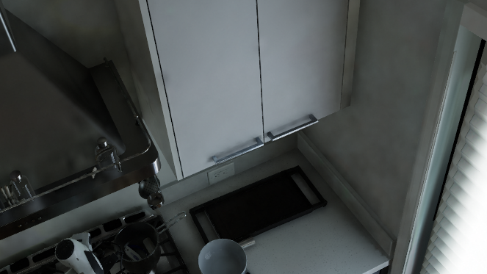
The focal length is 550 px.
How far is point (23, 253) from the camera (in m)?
2.193
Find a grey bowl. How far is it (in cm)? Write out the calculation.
Location: (221, 267)
Edges: (197, 263), (246, 263)
Span in the image = 246 - 197 = 49 px
Actual span ≈ 18.1 cm
Depth = focal length * actual span / span in the image = 550 * 18.1 / 49 = 203.2 cm
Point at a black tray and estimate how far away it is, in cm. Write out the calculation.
Location: (233, 220)
Edges: (199, 232), (313, 185)
Span in the image = sqrt((313 - 199)^2 + (232 - 185)^2) = 123 px
Actual span ≈ 51.8 cm
Depth = focal length * actual span / span in the image = 550 * 51.8 / 123 = 231.6 cm
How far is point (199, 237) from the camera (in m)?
2.191
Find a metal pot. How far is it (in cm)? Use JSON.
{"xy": [132, 231], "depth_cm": 213.5}
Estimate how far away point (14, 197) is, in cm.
138.8
